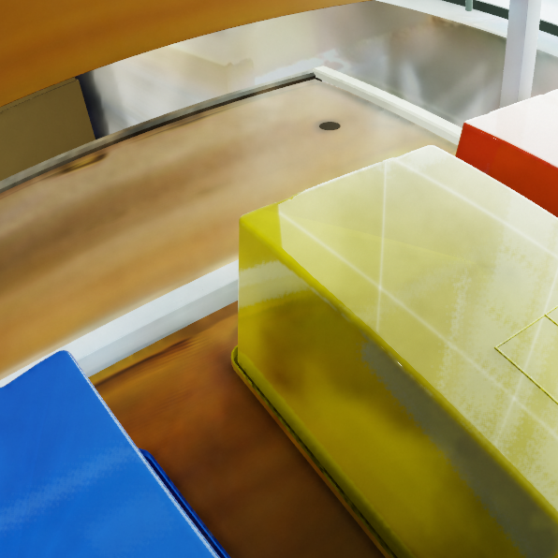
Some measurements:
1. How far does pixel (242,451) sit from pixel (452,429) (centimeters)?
About 19.9 centimeters
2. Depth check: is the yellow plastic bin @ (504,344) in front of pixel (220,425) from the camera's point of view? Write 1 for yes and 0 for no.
1
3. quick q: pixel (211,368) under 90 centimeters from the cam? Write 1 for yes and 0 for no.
1
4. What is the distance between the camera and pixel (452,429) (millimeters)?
About 245 millimeters
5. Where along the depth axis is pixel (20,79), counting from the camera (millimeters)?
About 322 millimeters
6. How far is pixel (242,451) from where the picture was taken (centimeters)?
About 40.1 centimeters
